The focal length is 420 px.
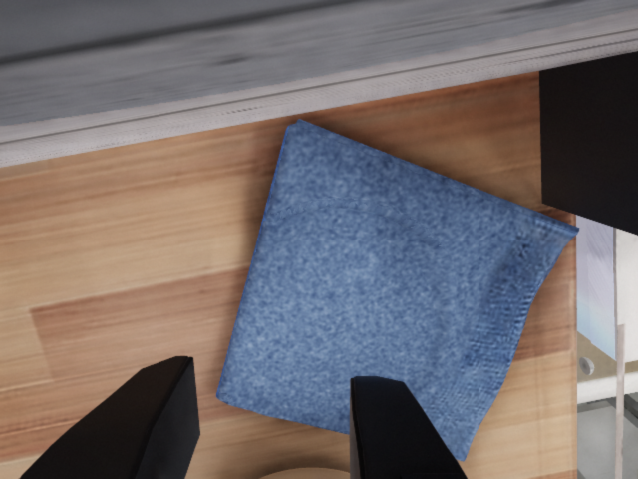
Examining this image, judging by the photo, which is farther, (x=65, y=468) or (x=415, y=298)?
(x=415, y=298)

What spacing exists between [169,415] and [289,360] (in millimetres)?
71

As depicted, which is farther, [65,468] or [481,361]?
[481,361]

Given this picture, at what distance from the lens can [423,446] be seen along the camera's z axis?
7.6 centimetres

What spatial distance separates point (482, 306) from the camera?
0.497 ft

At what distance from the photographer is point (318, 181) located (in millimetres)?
132

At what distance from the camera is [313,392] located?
159 millimetres

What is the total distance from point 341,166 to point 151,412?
8.4 cm

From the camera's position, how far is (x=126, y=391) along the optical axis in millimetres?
88

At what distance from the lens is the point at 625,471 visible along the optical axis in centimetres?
61.8

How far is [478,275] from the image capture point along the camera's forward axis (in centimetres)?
14.7

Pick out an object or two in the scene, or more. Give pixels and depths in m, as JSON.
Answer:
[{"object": "blue folded cloth", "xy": [461, 261], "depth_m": 0.145}]

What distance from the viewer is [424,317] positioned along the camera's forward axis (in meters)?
0.15

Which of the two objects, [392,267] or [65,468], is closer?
[65,468]

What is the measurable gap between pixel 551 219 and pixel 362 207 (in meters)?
0.06

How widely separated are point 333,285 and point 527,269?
6.7 centimetres

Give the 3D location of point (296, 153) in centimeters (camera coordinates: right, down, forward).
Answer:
(-0.7, -2.6, 12.9)

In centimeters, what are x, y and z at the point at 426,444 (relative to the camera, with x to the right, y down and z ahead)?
(1.9, 3.7, 7.6)
